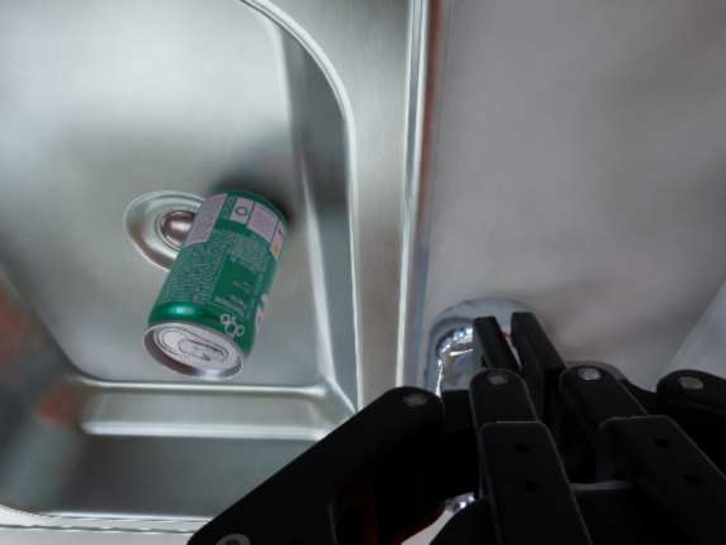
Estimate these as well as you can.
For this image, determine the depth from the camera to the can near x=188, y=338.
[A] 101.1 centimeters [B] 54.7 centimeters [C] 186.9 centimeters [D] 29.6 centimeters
D
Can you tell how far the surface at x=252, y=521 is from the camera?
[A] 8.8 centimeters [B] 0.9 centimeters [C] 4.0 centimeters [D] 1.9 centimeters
A
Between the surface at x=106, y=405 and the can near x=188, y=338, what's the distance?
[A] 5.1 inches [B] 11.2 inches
B
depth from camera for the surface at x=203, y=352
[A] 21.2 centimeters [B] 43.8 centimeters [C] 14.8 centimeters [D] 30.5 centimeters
D
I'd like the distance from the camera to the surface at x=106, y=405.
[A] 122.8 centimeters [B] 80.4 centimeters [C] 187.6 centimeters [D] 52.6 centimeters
D
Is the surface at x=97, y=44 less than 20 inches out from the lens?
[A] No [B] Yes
B
